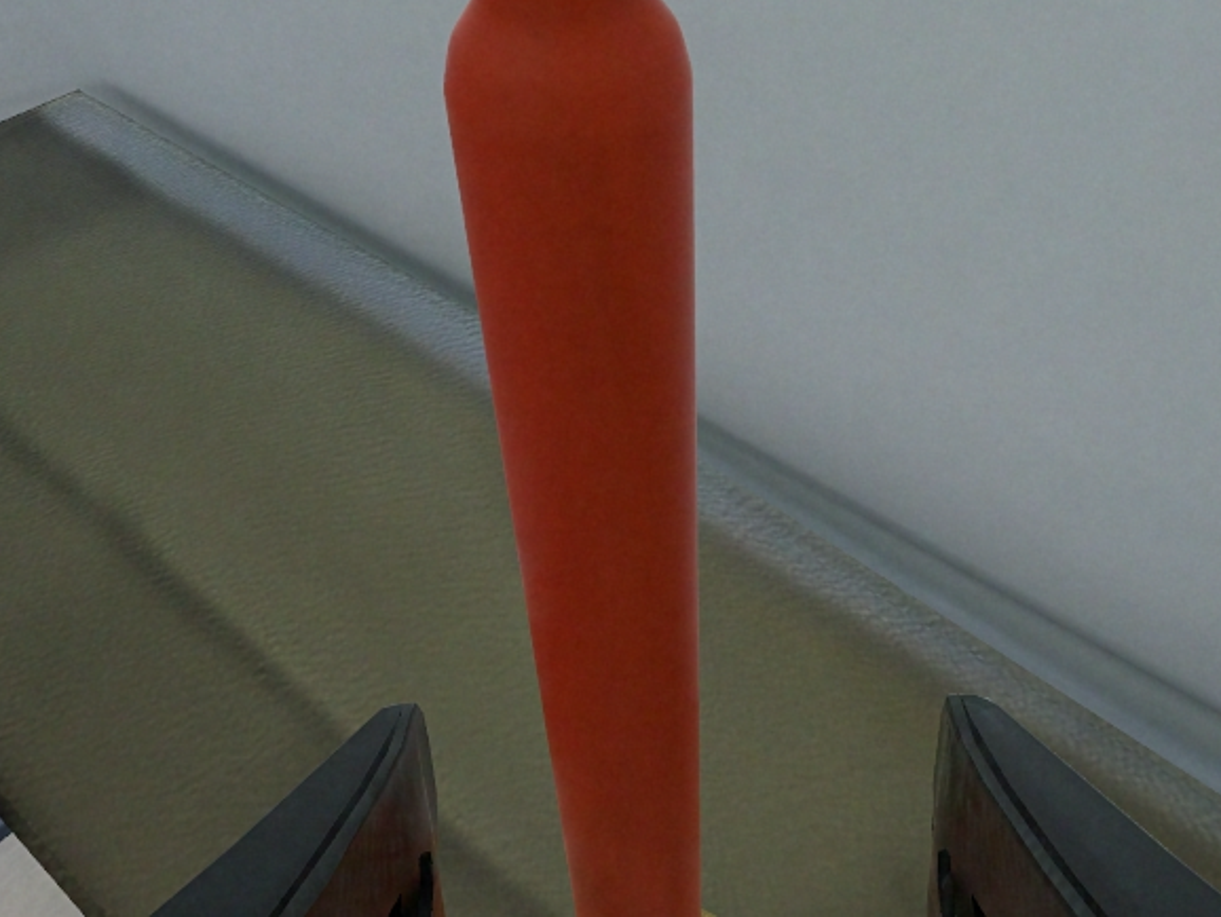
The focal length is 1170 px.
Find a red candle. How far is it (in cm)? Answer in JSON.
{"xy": [550, 98], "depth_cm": 4.9}
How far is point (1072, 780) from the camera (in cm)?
8.2
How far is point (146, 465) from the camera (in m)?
0.32
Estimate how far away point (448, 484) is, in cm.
31.0
